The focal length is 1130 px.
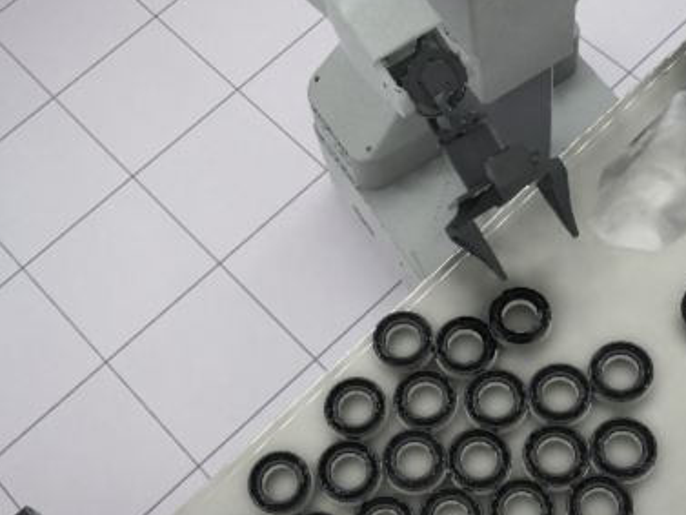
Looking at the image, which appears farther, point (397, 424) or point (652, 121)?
point (652, 121)

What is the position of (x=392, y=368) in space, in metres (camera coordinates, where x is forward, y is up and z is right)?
(1.314, -0.130, 0.057)

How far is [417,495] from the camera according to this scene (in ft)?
4.129

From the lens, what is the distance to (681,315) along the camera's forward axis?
1.285 metres

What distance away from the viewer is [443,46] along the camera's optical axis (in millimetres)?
1252

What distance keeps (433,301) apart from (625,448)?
28.4cm

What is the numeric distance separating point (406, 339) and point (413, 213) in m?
0.710

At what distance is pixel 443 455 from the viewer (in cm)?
125.6

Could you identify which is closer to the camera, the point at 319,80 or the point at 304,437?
the point at 304,437

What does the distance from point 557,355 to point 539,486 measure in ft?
0.531

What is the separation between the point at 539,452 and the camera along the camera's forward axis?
1.258 metres

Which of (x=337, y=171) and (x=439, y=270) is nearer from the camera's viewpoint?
(x=439, y=270)

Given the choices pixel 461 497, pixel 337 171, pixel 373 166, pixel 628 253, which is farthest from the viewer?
pixel 337 171

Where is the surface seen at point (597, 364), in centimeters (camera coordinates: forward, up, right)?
(127.3, -12.2, 29.0)

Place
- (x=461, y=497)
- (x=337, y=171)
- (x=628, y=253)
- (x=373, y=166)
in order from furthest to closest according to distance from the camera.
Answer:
1. (x=337, y=171)
2. (x=373, y=166)
3. (x=628, y=253)
4. (x=461, y=497)

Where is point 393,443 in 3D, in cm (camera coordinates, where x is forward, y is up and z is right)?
(126.8, -21.0, 5.8)

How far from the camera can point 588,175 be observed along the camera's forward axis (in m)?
1.400

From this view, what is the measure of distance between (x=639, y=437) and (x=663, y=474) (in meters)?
0.048

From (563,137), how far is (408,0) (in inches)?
35.08

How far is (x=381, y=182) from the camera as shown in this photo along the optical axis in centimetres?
203.5

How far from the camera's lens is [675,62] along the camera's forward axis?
145.1 cm

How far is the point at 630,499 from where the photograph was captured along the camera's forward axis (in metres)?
1.200

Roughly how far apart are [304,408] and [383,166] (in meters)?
0.757
